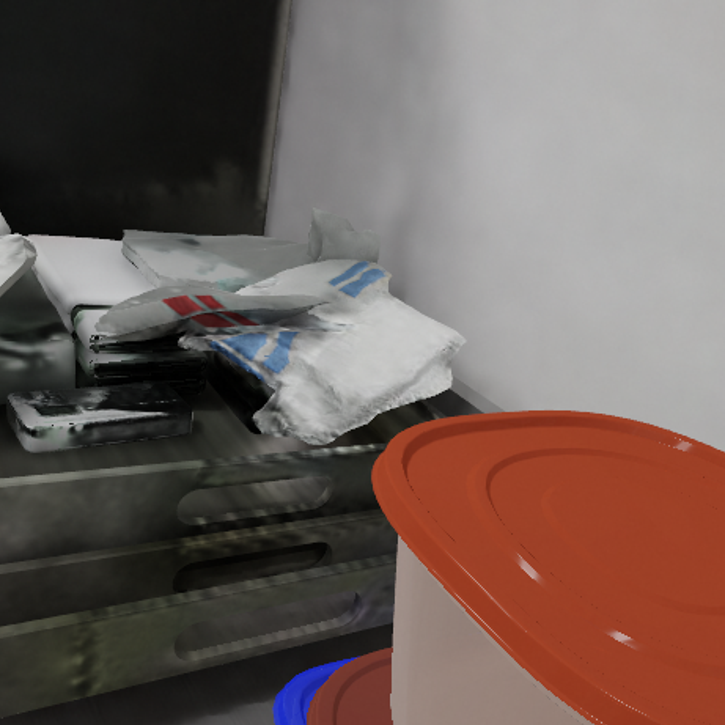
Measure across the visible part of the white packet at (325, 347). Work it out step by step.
Physical size ≈ 13.2 cm
Edge pixels: (220, 394), (413, 308)
Size in pixels = √((413 − 220)² + (394 − 308)²) = 211 px
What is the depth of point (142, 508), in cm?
35.8
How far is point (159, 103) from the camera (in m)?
0.687
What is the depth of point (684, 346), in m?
0.423
